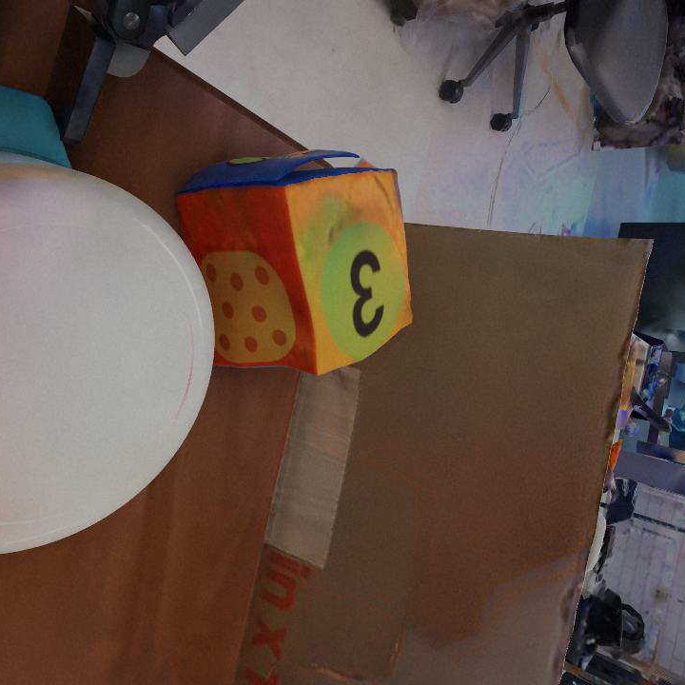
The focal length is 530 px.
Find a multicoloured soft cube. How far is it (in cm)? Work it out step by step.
Location: (331, 264)
Opposite edges: (283, 156), (308, 373)
Apparent size = √((308 - 283)² + (373 - 156)²) = 218 px
Physical size ≈ 8.9 cm
Depth = focal length × physical size / apparent size = 530 × 8.9 / 218 = 21.6 cm
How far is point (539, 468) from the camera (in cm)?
27.8
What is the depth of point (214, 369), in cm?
28.1
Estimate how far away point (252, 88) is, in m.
1.20
